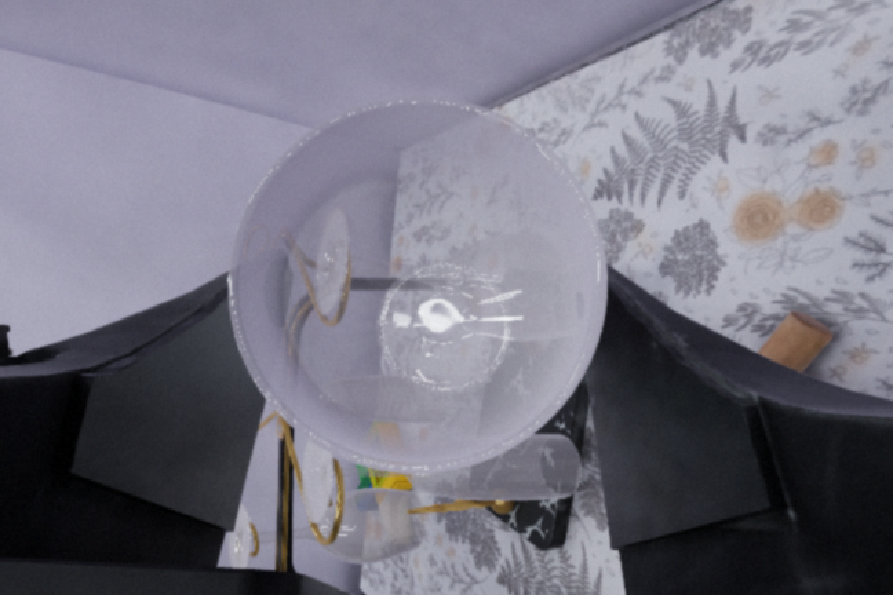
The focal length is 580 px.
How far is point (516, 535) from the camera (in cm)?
61.8
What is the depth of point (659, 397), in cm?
9.9
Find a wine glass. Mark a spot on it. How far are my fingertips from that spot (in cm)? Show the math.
Where the fingertips would meet: at (434, 247), depth ~ 14.4 cm
Wine glass: at (345, 266), depth ~ 17.7 cm
Ahead = object depth - fingertip depth = 17.7 - 14.4 = 3.3 cm
Right of the fingertips ~ -2.7 cm
Down from the fingertips ~ 0.3 cm
Total distance = sqrt(ahead**2 + right**2 + down**2) = sqrt(3.3**2 + (-2.7)**2 + 0.3**2) = 4.3 cm
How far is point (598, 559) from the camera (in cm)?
52.2
